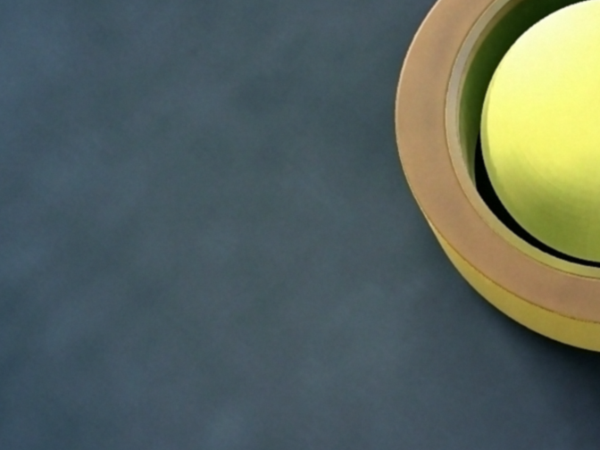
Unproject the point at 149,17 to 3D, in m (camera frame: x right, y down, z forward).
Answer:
(-0.043, -0.060, 0.443)

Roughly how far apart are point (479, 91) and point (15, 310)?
0.143 metres

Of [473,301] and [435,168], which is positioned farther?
[473,301]

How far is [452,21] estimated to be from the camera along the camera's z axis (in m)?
0.373

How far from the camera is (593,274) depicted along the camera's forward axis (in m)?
0.353

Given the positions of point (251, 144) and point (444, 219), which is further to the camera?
point (251, 144)

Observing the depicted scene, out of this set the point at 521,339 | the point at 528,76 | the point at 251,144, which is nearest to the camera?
the point at 528,76

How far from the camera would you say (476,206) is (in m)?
0.362

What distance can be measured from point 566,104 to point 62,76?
0.161m

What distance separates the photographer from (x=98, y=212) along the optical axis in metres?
0.434

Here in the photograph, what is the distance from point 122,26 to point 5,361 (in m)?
0.101

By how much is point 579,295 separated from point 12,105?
0.594 ft

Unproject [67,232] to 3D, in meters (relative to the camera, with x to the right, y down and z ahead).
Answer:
(-0.065, 0.002, 0.434)

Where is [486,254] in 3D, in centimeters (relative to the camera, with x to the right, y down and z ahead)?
(4.4, 0.7, 35.9)

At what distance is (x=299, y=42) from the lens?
1.418ft

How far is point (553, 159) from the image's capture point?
1.153 feet

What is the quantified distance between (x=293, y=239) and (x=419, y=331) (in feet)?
0.142

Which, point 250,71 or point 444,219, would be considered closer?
point 444,219

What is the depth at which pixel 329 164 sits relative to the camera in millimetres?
423

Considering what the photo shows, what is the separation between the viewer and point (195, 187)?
1.409 ft

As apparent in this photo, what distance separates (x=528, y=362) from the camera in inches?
15.78

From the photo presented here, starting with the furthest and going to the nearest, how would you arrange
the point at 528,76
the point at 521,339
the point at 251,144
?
the point at 251,144
the point at 521,339
the point at 528,76
